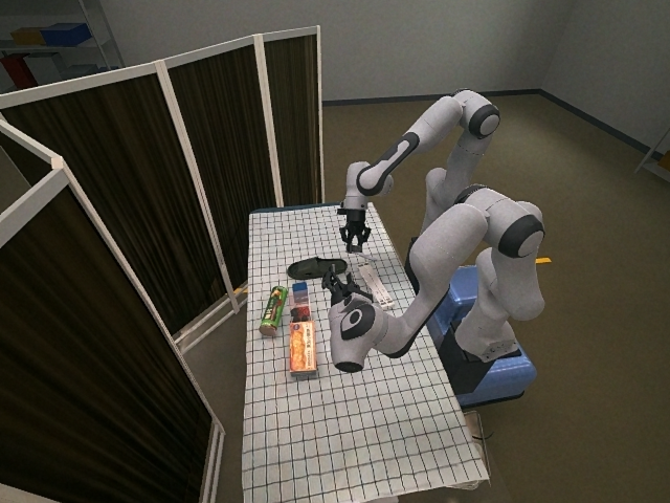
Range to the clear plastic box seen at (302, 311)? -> 1.2 metres
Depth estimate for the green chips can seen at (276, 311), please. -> 1.3 metres
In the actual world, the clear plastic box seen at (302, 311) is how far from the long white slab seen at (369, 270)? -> 0.4 metres
